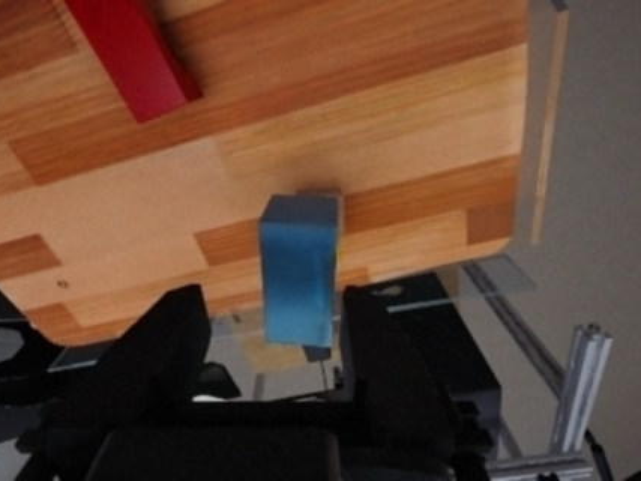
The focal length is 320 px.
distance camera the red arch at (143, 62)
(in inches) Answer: 5.8
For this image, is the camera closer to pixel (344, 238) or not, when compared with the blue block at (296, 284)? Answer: no
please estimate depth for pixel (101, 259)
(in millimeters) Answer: 236
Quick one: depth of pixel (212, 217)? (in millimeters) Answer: 222
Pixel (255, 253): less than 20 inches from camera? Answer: yes
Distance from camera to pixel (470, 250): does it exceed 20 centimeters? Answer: yes
